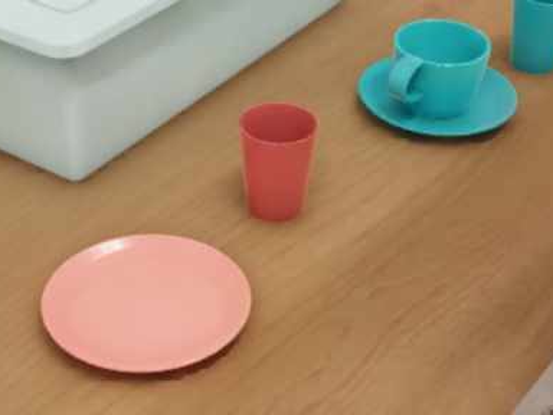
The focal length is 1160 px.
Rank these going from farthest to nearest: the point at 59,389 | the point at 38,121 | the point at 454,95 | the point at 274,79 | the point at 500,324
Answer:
the point at 274,79
the point at 454,95
the point at 38,121
the point at 500,324
the point at 59,389

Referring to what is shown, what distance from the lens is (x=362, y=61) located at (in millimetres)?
771

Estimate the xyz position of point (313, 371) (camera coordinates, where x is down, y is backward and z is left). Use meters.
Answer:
(0.075, -0.530, -0.017)

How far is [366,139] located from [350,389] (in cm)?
21.2

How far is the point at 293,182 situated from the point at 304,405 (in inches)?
5.38

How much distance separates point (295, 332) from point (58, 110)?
0.18 meters

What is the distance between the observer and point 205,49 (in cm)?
70.2

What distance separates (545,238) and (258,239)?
0.15 metres

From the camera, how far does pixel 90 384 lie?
51.9 cm

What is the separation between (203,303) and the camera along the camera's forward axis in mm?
560

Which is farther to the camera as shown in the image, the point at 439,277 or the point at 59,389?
the point at 439,277

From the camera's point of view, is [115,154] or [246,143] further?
[115,154]

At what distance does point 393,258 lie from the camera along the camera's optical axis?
1.968 feet

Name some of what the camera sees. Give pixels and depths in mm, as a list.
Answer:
- red cup [275,136]: 627 mm
- teal teacup [444,59]: 730 mm
- pink plate [133,323]: 547 mm

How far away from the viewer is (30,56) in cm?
60.6

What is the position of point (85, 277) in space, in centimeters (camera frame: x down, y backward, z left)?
(3.4, -57.0, 9.4)

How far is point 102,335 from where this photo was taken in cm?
54.0

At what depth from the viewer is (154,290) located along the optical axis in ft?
1.86
